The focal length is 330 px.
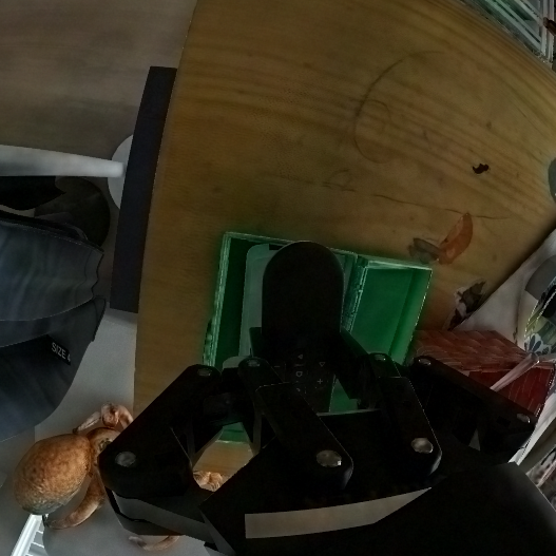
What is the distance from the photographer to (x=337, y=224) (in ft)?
0.78

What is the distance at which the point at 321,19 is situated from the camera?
0.652 feet

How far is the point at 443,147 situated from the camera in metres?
0.23

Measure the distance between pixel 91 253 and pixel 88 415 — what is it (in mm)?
692

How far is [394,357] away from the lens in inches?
9.74

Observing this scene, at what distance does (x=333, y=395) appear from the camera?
265mm

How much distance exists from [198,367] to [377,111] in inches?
8.60

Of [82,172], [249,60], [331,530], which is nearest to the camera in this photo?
[331,530]

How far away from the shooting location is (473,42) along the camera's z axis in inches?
8.42

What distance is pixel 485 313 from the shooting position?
0.27 metres

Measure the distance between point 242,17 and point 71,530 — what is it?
3.780 feet

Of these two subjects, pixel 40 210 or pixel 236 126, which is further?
pixel 40 210

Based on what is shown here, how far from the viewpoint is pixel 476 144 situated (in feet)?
0.78

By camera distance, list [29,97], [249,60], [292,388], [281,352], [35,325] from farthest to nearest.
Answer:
[29,97] > [35,325] > [249,60] > [281,352] > [292,388]

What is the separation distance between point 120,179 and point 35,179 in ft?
2.35

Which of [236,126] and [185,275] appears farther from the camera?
[185,275]

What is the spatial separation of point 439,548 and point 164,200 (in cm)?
23.2

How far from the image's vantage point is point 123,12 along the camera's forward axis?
0.89 meters

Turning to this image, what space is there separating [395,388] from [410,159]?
0.654ft

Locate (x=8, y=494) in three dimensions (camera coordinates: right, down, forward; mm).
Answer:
(-974, 768, 724)

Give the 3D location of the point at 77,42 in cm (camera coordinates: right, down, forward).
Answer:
(-72.6, -94.6, 89.0)

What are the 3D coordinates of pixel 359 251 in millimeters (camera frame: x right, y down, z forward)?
(62, -21, 246)

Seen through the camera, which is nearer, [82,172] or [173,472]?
[173,472]
